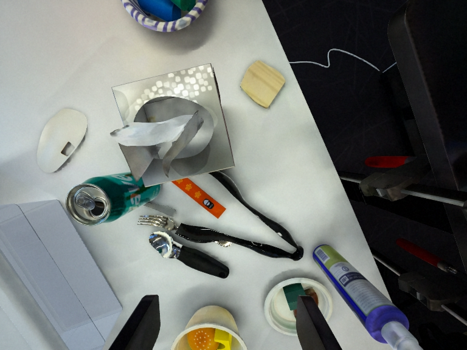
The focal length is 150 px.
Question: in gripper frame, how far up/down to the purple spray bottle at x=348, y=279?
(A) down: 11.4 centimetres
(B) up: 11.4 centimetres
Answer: (A) down: 11.4 centimetres

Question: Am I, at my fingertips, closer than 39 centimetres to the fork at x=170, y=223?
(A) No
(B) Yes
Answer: (B) Yes

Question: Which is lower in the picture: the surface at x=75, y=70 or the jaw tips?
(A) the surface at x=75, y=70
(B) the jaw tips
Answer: (B) the jaw tips

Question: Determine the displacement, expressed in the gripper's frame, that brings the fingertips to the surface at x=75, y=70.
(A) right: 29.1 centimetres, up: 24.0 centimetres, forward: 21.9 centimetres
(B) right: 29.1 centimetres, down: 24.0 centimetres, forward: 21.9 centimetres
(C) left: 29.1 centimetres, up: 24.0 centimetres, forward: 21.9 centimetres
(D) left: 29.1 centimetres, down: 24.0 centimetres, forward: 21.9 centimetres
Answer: (C) left: 29.1 centimetres, up: 24.0 centimetres, forward: 21.9 centimetres

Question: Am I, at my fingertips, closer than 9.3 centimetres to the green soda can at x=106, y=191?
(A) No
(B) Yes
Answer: (A) No

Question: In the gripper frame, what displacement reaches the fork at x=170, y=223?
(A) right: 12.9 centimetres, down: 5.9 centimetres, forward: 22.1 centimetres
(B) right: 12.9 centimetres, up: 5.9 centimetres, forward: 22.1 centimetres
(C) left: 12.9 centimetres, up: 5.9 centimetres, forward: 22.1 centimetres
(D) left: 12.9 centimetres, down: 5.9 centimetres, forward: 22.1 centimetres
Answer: (D) left: 12.9 centimetres, down: 5.9 centimetres, forward: 22.1 centimetres

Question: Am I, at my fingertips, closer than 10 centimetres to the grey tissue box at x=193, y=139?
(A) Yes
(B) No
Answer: (B) No

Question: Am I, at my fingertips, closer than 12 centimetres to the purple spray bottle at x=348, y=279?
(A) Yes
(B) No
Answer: (B) No

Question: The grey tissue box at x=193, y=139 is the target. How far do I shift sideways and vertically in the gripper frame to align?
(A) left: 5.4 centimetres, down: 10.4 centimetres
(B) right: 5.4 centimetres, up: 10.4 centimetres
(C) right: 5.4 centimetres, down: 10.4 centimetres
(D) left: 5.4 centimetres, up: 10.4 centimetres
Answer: (D) left: 5.4 centimetres, up: 10.4 centimetres

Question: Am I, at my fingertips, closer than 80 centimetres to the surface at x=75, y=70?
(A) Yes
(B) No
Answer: (A) Yes

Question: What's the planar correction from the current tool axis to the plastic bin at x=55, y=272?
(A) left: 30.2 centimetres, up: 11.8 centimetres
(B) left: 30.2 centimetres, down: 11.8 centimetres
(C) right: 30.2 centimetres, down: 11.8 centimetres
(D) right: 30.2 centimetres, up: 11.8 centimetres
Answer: (B) left: 30.2 centimetres, down: 11.8 centimetres

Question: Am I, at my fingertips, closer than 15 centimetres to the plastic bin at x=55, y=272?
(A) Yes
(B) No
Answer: (B) No

